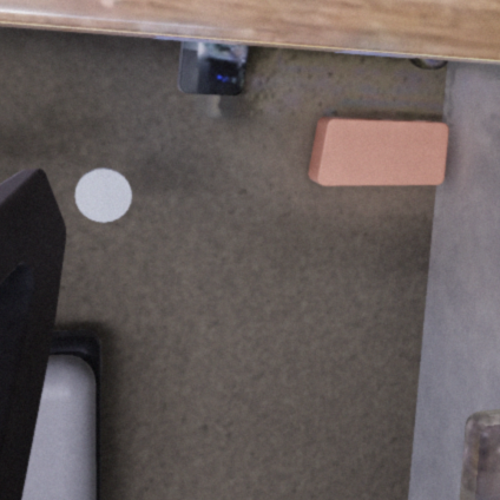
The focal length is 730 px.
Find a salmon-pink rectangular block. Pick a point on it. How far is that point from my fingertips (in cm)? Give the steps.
Where the fingertips would meet: at (336, 189), depth ≈ 11.8 cm
Salmon-pink rectangular block: at (397, 153), depth ≈ 114.4 cm
Forward = object depth − fingertip depth = 114.4 − 11.8 = 102.6 cm
Right of the fingertips ≈ 7.3 cm
Down from the fingertips ≈ -7.7 cm
Total distance = √(forward² + right² + down²) = √(102.6² + 7.3² + (-7.7)²) = 103.1 cm
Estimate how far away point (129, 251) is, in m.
1.100
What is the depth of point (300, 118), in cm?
114.7
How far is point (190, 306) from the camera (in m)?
1.143
